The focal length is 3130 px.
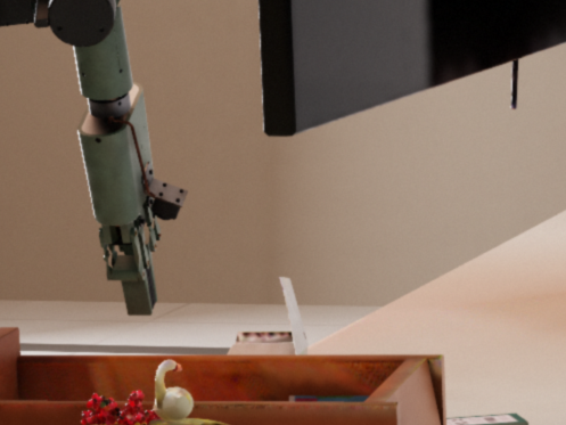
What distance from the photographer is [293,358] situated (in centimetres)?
288.1

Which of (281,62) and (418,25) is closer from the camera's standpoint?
(281,62)

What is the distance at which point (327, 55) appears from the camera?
2240mm

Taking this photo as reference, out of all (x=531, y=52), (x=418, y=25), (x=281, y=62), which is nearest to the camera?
(x=281, y=62)

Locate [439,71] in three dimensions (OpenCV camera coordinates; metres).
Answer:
(0.124, -0.113, 2.502)

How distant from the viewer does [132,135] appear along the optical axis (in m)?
2.740

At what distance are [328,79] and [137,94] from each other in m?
0.561

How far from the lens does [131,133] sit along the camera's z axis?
2747 millimetres

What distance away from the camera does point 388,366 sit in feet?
9.384

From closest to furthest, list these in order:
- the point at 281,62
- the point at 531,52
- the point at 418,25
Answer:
the point at 281,62 < the point at 418,25 < the point at 531,52

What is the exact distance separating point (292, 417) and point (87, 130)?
313 millimetres

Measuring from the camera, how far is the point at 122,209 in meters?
2.758

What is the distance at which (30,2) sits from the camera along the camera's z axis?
266.1cm

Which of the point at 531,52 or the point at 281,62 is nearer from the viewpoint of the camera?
the point at 281,62

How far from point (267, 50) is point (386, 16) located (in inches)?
8.74

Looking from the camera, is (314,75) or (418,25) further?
(418,25)

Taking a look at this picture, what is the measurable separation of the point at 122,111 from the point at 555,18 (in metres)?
0.409

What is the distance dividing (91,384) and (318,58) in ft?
2.561

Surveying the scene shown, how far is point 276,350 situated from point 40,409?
500 mm

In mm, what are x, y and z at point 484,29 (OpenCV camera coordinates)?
(169, -153, 2626)

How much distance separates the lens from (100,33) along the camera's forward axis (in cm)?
261.9

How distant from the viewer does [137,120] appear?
276.7 cm

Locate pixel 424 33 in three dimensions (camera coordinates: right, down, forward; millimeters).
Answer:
(111, -140, 2463)
